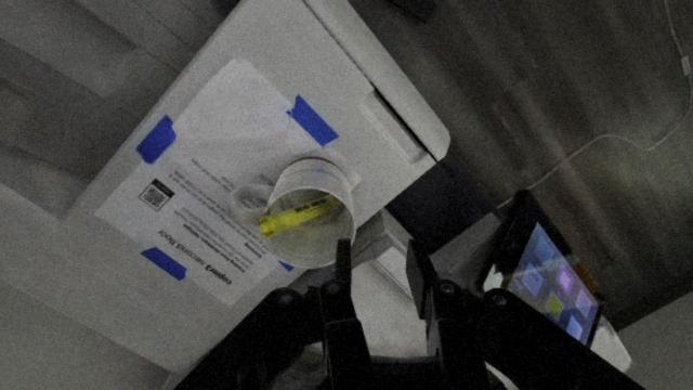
Prompt: What's the length of the vector from the spot at (459, 115) to the yellow highlighter near (322, 204)?
A: 47.5 in B: 21.6 in
Response: A: 47.5 in

Prompt: What's the length of the vector from the spot at (69, 354) to the spot at (449, 55)?
A: 34.9 in B: 12.9 in C: 21.2 in D: 57.4 in
Response: D: 57.4 in

Prompt: What's the length of the vector from the spot at (496, 148) to the spot at (69, 333)?
A: 109.1 in B: 338.0 in C: 192.0 in D: 61.9 in
Response: D: 61.9 in

Prompt: What's the length of the vector from the spot at (232, 144) to the spot at (1, 3)?
A: 26.3 in B: 16.9 in C: 7.0 in D: 10.9 in
Response: D: 10.9 in

Prompt: Which is closer to the camera if you compare the yellow highlighter near (322, 204) and the spot at (496, 148)?
A: the spot at (496, 148) B: the yellow highlighter near (322, 204)
Response: B: the yellow highlighter near (322, 204)

